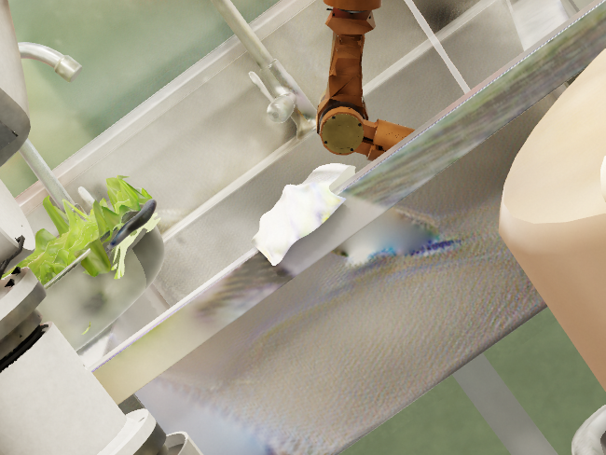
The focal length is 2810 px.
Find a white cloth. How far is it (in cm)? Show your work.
Pixel: (307, 199)
Opposite edges: (258, 249), (344, 164)
Size in the image = √((344 − 258)² + (249 − 164)²) = 121 px
Actual size ≈ 11.8 cm
Distance = focal length × actual size ÷ size in the image = 2810 × 11.8 ÷ 121 = 274.0 cm
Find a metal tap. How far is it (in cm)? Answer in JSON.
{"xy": [62, 69], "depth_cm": 304.7}
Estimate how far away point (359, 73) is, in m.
2.83
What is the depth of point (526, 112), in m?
2.71
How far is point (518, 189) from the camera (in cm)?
130.5
